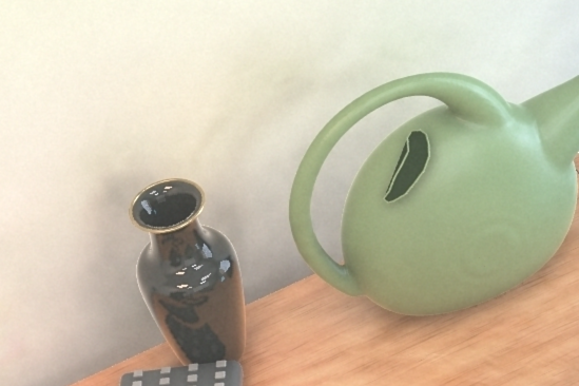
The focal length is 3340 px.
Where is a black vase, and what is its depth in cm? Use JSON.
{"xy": [204, 301], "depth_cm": 231.3}
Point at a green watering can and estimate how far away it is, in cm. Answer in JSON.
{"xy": [482, 156], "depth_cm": 228.1}
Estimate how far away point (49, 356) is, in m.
2.453
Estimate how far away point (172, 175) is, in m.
2.392
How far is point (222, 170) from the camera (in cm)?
240.5
